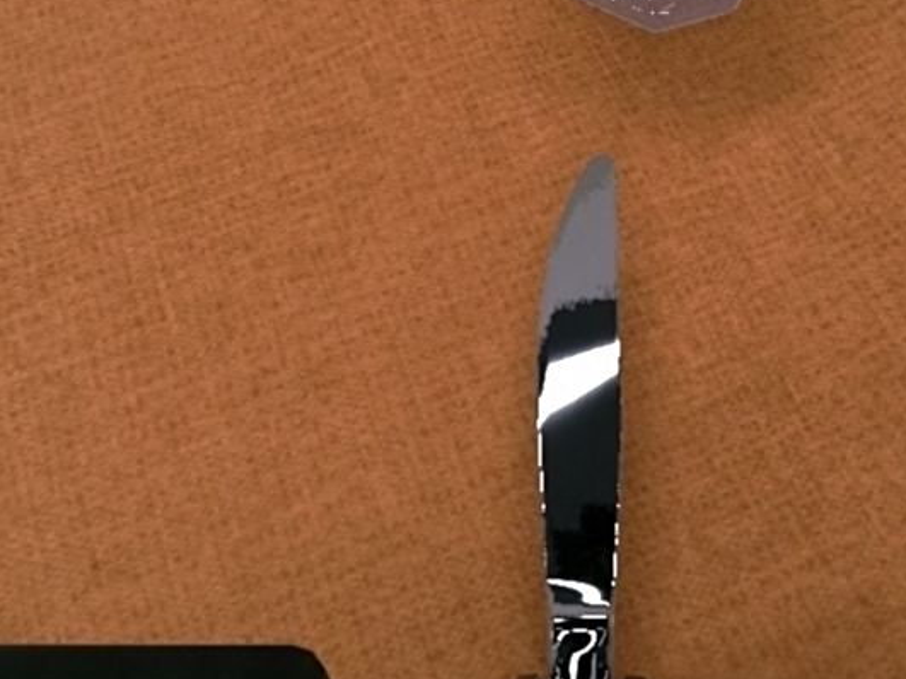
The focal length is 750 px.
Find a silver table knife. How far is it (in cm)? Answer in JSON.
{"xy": [586, 591], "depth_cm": 12.9}
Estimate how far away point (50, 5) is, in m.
0.226
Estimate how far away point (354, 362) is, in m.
0.190
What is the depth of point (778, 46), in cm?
22.6
